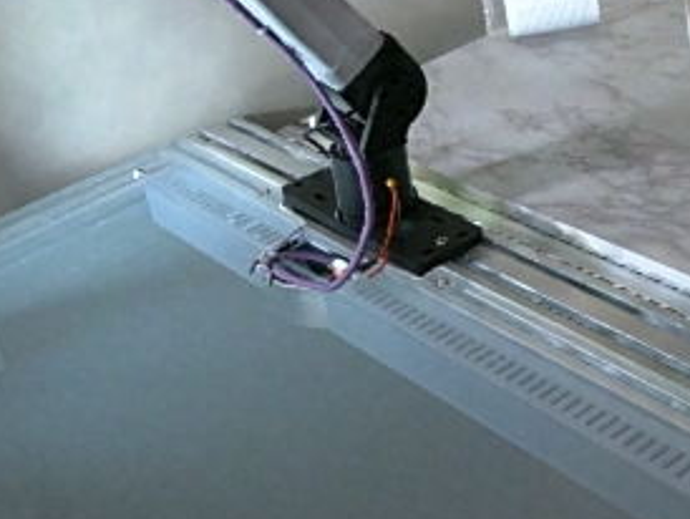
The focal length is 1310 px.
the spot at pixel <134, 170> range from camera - 1263mm
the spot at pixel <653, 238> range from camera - 976mm
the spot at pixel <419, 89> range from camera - 1022mm
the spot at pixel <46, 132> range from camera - 1242mm
